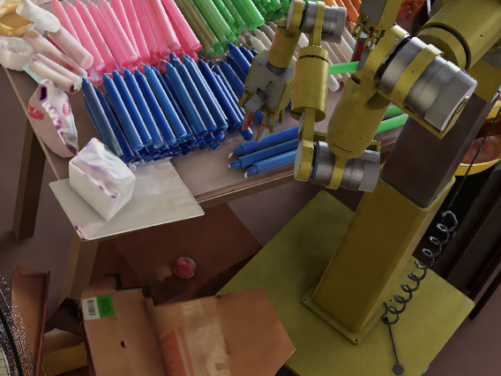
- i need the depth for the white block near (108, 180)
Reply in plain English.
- In this image, the depth of the white block near (108, 180) is roughly 2.4 m.
